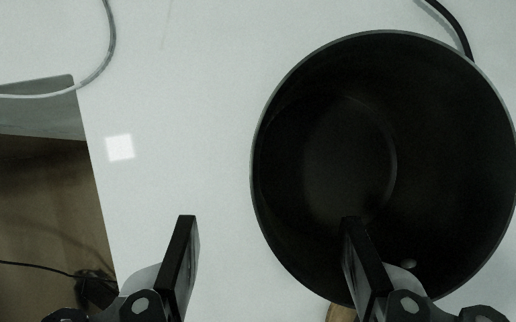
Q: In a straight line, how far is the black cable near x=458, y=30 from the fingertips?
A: It's 10.9 in.
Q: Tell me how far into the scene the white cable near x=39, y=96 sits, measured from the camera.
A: Close to 9.7 in.
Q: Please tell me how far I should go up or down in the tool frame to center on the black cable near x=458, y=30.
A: You'd move 2.6 in up.
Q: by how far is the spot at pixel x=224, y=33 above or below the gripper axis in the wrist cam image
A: Looks like 2.5 in up.
